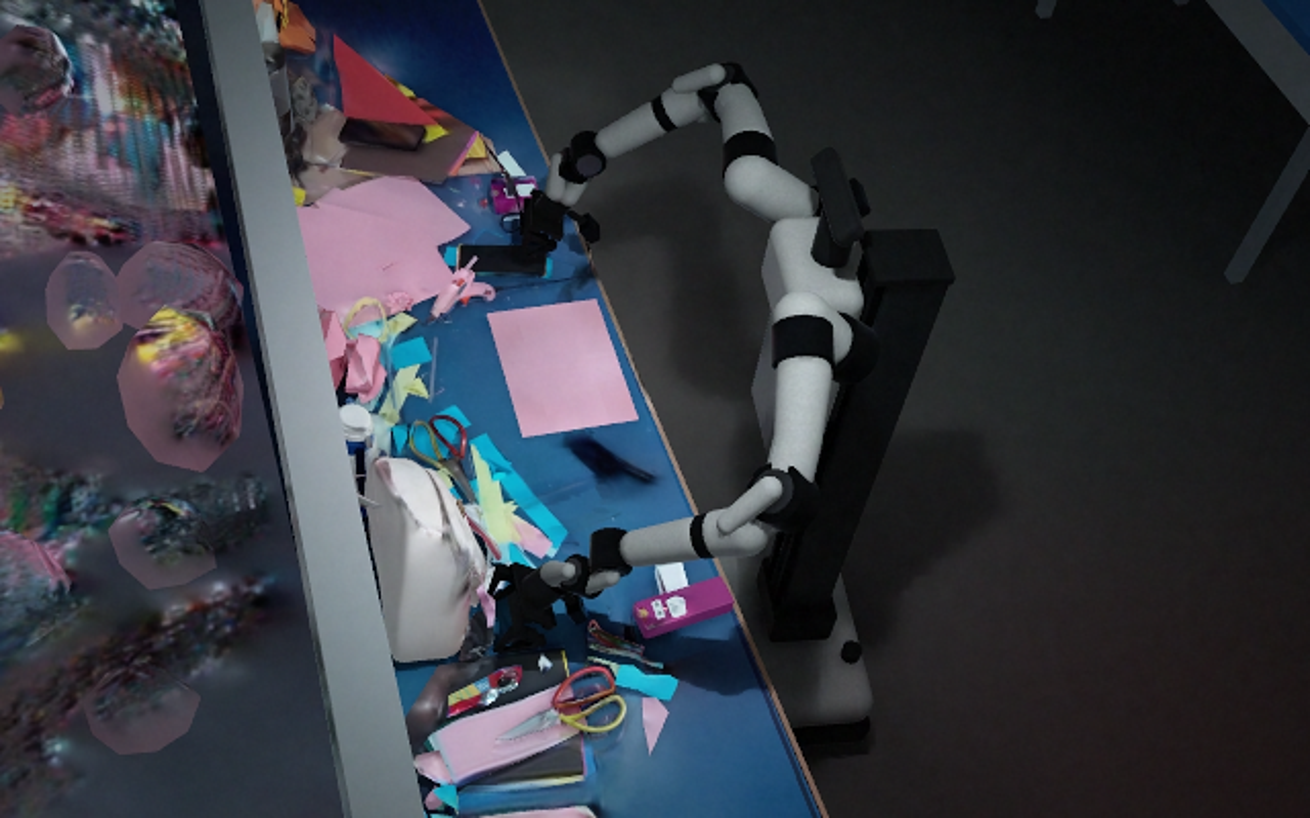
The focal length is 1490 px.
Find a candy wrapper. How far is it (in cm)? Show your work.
Position in the image: (475, 692)
Opposite edges: (446, 712), (521, 671)
Apparent size = sqrt((521 - 446)**2 + (712 - 671)**2) = 85 px
Physical size ~ 12.9 cm
Depth = focal length * physical size / apparent size = 1490 * 12.9 / 85 = 226.1 cm
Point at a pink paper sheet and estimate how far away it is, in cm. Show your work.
Position in the image: (570, 381)
Opposite edges: (507, 382), (613, 351)
Apparent size = sqrt((613 - 507)**2 + (382 - 351)**2) = 110 px
Physical size ~ 20.8 cm
Depth = focal length * physical size / apparent size = 1490 * 20.8 / 110 = 281.7 cm
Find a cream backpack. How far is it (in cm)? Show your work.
Position in the image: (424, 585)
Opposite edges: (407, 458), (448, 656)
Apparent size = sqrt((448 - 407)**2 + (656 - 458)**2) = 202 px
Physical size ~ 31.0 cm
Depth = focal length * physical size / apparent size = 1490 * 31.0 / 202 = 228.7 cm
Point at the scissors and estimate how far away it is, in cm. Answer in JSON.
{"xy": [533, 722], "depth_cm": 223.0}
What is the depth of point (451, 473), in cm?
250.8
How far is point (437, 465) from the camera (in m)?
2.52
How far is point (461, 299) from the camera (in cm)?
273.7
